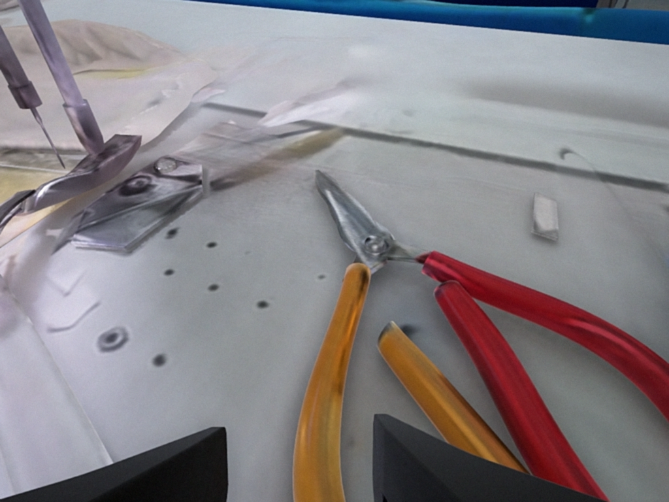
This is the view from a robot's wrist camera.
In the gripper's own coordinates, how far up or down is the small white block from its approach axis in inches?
You need 1.7 inches up.
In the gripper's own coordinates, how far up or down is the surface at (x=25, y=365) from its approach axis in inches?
You need 0.1 inches up.
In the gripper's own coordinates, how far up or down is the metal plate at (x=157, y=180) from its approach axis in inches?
You need 2.3 inches up.
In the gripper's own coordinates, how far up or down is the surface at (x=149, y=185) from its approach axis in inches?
You need 2.2 inches up.
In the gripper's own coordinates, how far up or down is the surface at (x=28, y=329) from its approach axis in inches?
You need 0.4 inches up.
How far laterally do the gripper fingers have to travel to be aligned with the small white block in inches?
Approximately 3.6 inches to the right.
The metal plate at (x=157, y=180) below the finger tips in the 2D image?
No.
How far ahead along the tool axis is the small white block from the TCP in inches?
Approximately 3.5 inches.
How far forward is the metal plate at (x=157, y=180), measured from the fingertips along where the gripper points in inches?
4.4 inches ahead.
